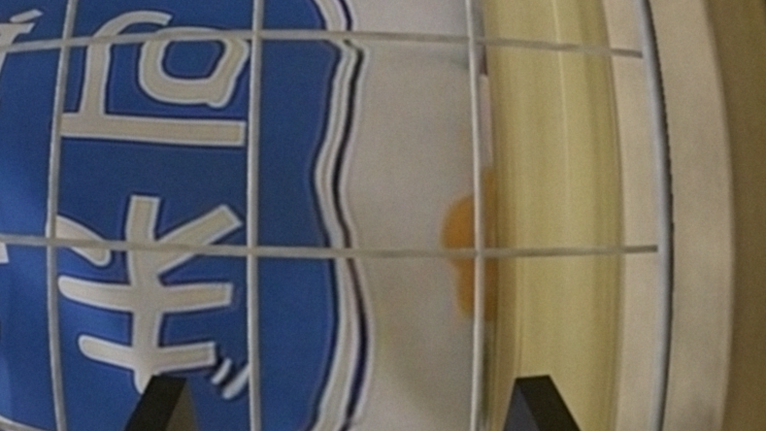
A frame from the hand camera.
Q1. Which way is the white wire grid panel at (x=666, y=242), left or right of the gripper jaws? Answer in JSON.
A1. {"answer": "right"}

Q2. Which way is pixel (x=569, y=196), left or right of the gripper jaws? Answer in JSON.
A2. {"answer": "right"}

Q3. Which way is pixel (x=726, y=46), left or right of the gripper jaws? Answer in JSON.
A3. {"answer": "right"}

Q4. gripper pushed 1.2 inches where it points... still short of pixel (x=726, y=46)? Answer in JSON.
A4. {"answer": false}

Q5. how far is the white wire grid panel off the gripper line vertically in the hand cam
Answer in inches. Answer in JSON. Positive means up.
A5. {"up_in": 1.0}

